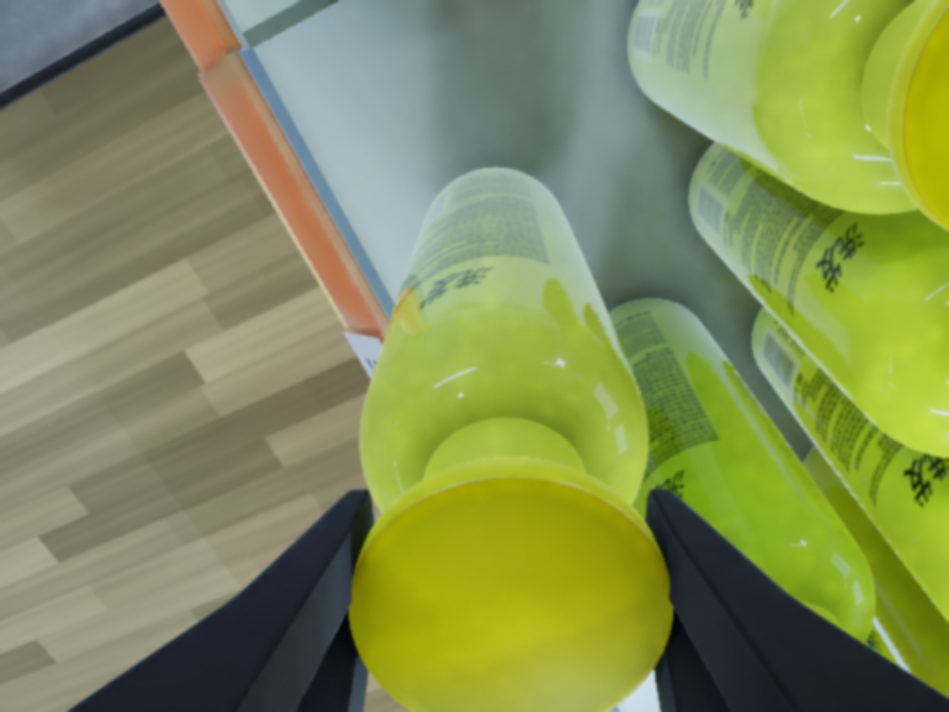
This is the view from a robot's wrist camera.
Input: Which gripper-frame move puts the fingers right at the yellow-green bottle at 539,340? Round it. Spell it out.
Output: Zero inches to the right, then one inch up, then one inch forward.
